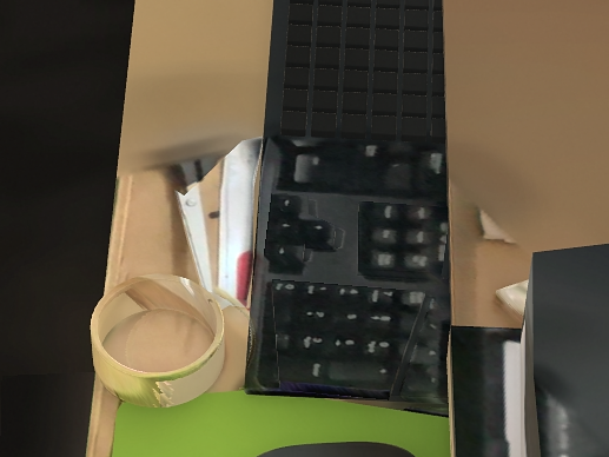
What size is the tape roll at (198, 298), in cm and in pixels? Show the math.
Physical size ≈ 8.2 cm
Opposite edges: (157, 274), (157, 407)
Apparent size = 407 − 274 = 133 px
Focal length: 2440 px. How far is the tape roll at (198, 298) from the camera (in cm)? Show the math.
Distance = focal length × physical size / apparent size = 2440 × 8.2 / 133 = 150.4 cm
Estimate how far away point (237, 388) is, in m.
1.425
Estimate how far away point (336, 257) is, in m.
1.478
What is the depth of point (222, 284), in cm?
146.2
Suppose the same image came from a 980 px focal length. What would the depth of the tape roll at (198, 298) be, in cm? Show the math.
Distance = focal length × physical size / apparent size = 980 × 8.2 / 133 = 60.4 cm
